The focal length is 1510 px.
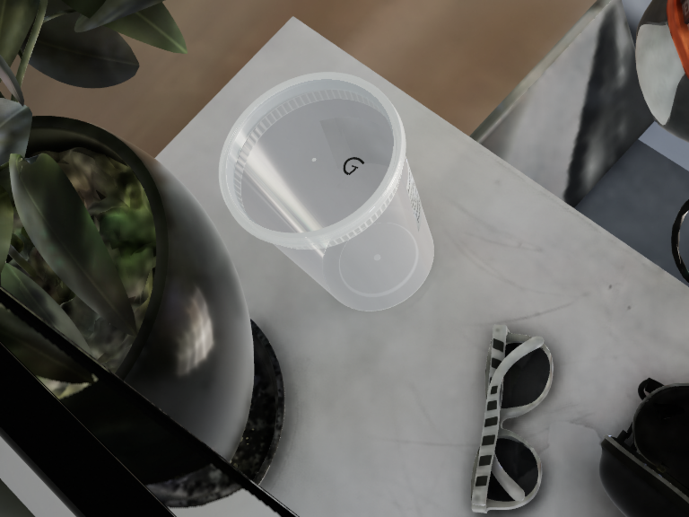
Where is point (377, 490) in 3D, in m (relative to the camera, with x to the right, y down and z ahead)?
(0.021, 0.147, 0.957)

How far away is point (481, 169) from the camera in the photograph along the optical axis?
104.0 cm

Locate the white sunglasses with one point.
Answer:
(506, 480)

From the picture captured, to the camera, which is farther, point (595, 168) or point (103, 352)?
point (595, 168)

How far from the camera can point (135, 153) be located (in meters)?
0.832

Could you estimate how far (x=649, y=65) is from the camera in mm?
895

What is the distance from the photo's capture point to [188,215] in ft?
2.717

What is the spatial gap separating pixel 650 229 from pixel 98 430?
3.994ft

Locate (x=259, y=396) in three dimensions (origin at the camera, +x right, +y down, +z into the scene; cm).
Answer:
(-5.7, 9.2, 101.0)

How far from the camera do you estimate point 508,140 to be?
138.6cm

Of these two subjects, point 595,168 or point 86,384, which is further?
point 595,168

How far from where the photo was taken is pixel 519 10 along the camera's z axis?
1.852 metres

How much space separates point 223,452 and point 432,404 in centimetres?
15.6

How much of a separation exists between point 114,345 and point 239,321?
7.7 centimetres

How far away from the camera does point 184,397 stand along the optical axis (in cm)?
80.3

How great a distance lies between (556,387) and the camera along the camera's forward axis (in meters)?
0.949

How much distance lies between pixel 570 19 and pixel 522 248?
0.881 metres

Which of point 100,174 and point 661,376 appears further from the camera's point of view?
point 661,376
